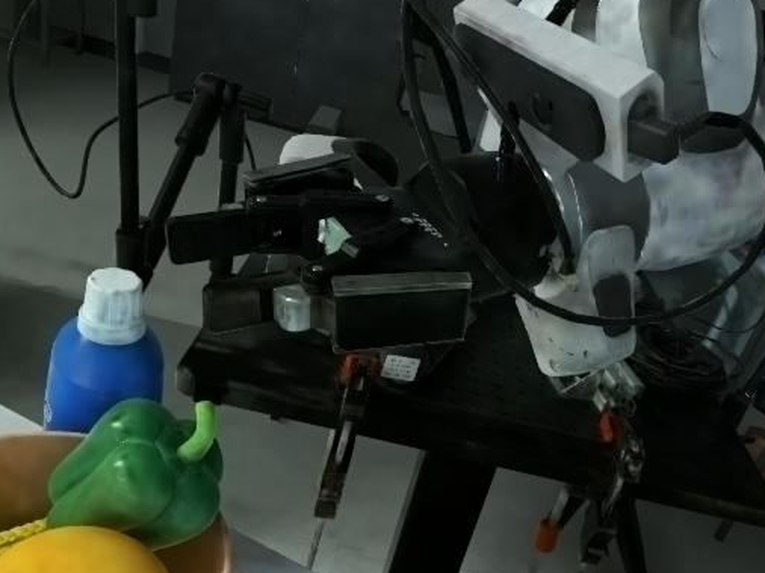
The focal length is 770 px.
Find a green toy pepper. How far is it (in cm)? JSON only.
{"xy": [182, 461], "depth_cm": 26.1}
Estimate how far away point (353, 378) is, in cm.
67.7
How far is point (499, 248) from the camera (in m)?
0.367
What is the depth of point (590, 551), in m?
0.732
